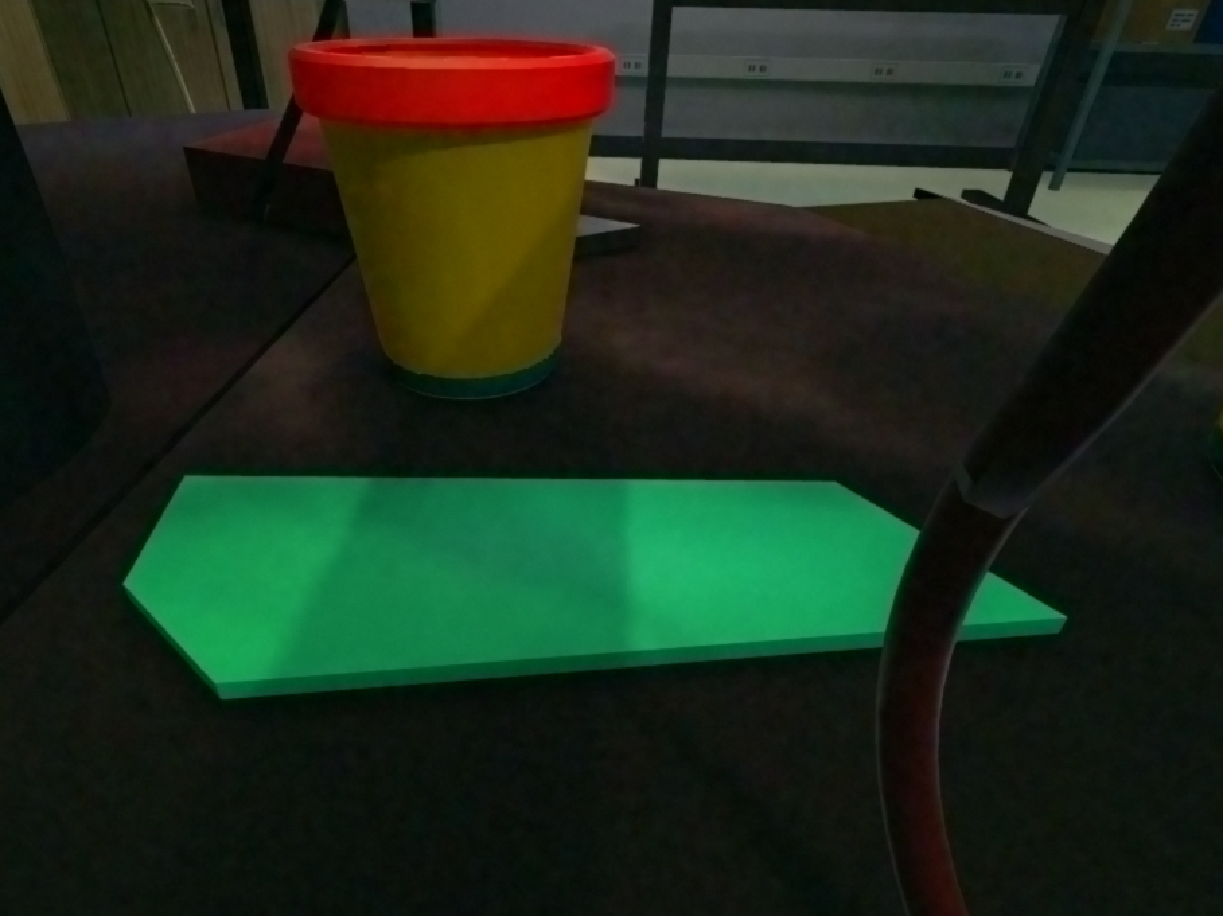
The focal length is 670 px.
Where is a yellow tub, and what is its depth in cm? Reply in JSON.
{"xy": [425, 199], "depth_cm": 10.5}
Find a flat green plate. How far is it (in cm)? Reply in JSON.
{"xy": [518, 587], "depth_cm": 8.5}
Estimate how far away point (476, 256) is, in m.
0.111
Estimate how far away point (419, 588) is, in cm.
8.5
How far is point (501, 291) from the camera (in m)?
0.117
